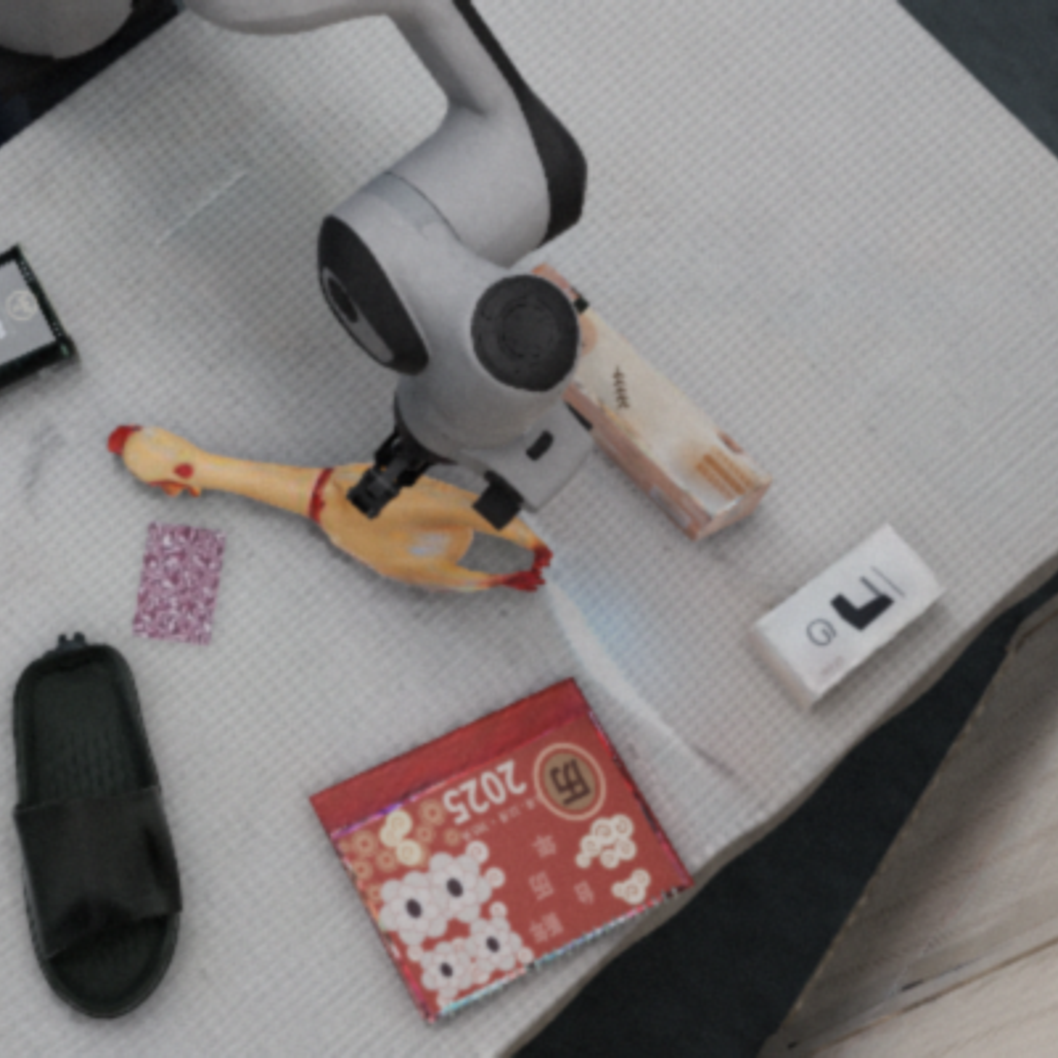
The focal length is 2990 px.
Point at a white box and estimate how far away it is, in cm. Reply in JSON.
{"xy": [837, 620], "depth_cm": 222.6}
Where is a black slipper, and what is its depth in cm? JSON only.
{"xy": [96, 768], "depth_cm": 217.8}
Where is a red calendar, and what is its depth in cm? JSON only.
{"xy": [435, 826], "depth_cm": 219.6}
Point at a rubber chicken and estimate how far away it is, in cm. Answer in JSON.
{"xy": [435, 511], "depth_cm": 219.6}
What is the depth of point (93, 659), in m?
2.19
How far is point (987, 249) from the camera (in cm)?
236.8
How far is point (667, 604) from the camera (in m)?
2.27
